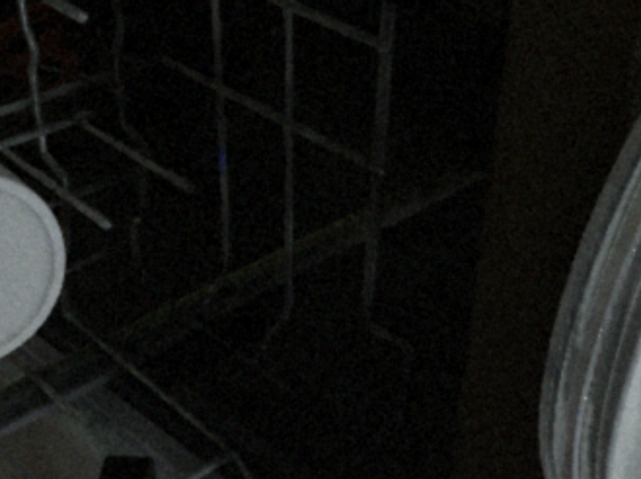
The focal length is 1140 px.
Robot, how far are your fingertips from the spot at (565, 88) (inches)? 5.9 in.
